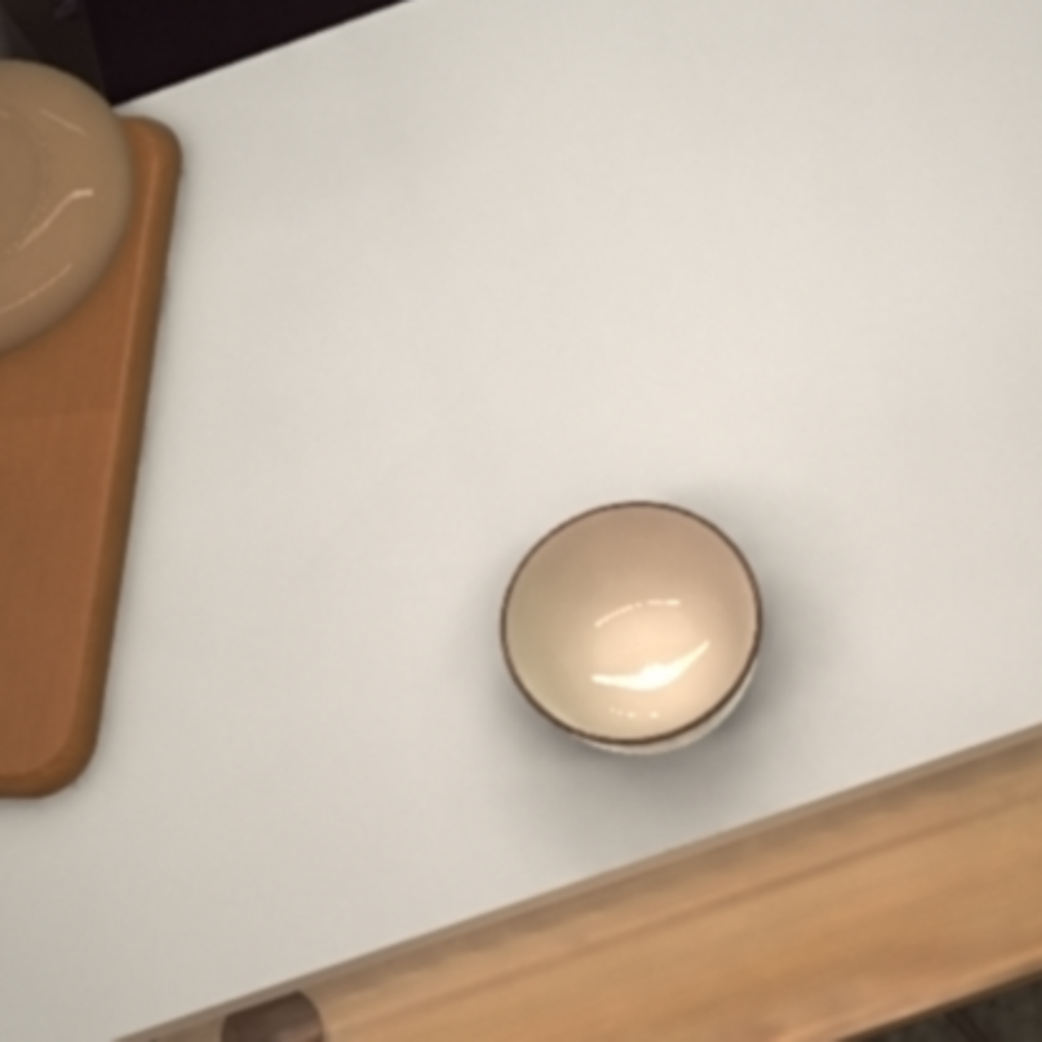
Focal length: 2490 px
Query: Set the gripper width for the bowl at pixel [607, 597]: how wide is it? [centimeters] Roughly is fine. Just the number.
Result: 12
